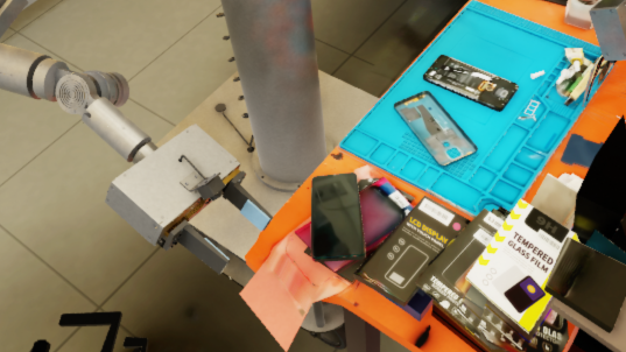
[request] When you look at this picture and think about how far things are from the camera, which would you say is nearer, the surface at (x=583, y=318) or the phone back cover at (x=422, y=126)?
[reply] surface at (x=583, y=318)
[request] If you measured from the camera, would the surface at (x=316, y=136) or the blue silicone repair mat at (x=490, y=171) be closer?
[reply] blue silicone repair mat at (x=490, y=171)
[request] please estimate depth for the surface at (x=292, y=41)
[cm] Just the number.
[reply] 113
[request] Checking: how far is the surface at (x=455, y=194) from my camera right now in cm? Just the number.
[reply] 105
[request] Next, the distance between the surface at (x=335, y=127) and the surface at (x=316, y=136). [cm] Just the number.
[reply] 19
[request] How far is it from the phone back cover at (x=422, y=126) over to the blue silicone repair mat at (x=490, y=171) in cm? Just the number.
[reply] 14
